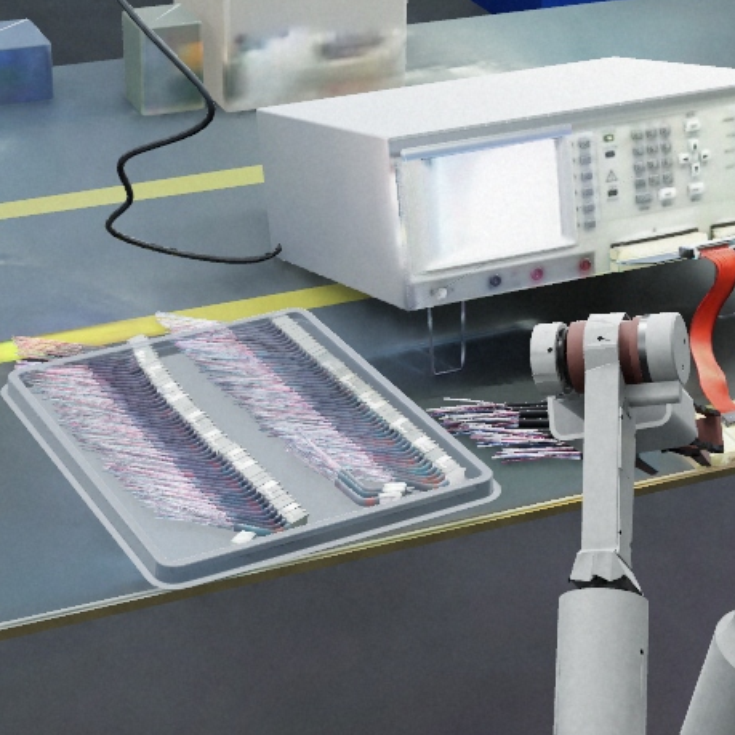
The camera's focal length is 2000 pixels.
Question: More than 3 m between the camera and the spot at pixel <369, 231>? Return a boolean.
Answer: False

Question: Depth to the wire harnesses seen at <314, 402>, please.
Answer: 1.77 m

Question: Estimate the distance between the camera and the electronic tester seen at <713, 151>.
Answer: 1.84 m

Question: Distance of the spot at pixel <572, 208> from the lens?
Answer: 1.79 m

Question: From the camera, how far is the spot at pixel <377, 85>?
Answer: 2.50 m

